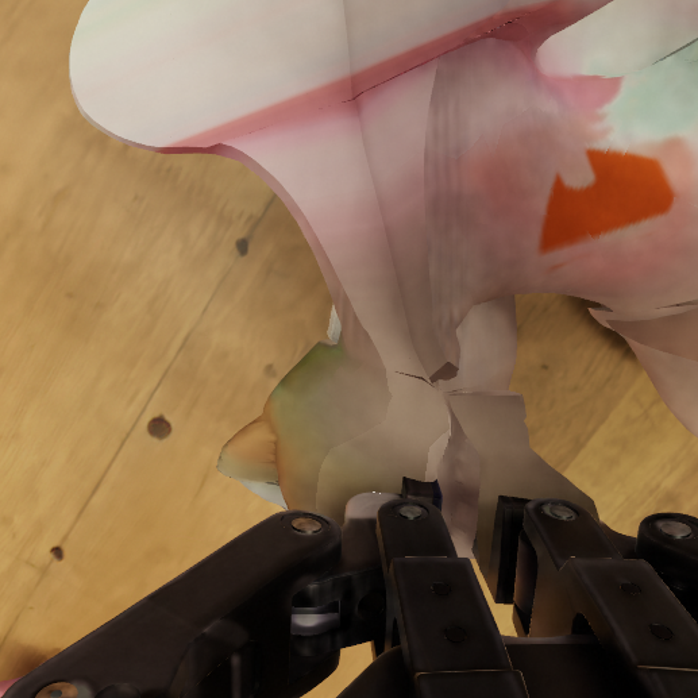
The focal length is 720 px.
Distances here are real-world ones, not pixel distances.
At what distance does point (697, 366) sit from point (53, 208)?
0.213m

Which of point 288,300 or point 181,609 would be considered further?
point 288,300

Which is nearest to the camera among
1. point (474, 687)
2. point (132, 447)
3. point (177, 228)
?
point (474, 687)

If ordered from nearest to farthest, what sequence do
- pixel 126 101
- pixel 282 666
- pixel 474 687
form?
pixel 474 687 → pixel 282 666 → pixel 126 101

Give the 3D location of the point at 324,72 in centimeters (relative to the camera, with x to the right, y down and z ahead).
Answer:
(-0.5, -5.2, 13.7)

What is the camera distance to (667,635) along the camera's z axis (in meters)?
0.086

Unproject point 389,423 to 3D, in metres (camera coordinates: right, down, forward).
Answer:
(0.008, 0.015, 0.141)

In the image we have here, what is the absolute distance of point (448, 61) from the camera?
0.116 metres

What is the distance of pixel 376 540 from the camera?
0.126 m

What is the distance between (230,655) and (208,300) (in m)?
0.182

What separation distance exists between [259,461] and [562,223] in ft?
0.269

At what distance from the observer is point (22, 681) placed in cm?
8.1

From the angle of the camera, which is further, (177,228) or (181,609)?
(177,228)

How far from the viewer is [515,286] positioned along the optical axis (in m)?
0.145

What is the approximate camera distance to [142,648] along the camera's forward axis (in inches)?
3.42

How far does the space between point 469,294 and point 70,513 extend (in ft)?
0.714

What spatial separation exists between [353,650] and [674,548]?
0.713 ft

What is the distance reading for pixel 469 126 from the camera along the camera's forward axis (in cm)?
12.1

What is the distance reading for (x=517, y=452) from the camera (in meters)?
0.133

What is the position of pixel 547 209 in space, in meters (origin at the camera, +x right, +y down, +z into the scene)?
(0.038, -0.026, 0.136)

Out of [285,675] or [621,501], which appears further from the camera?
[621,501]

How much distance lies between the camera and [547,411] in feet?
0.910

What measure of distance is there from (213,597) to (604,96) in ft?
0.397
